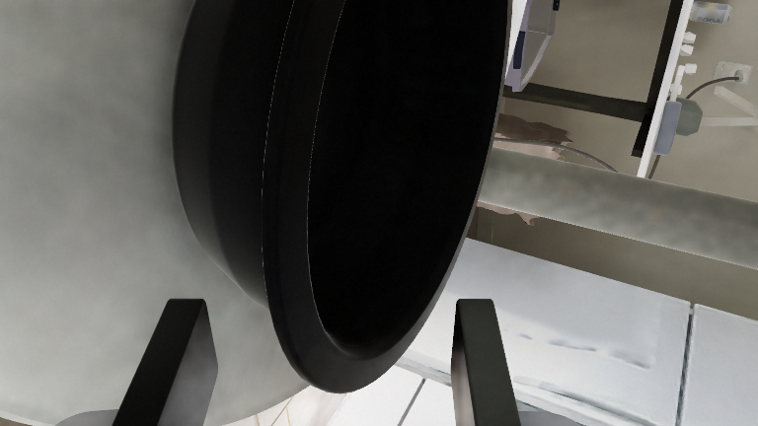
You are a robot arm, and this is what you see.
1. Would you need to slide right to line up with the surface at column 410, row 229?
yes
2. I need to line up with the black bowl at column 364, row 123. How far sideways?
right 0.3 cm
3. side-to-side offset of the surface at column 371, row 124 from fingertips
right 0.6 cm
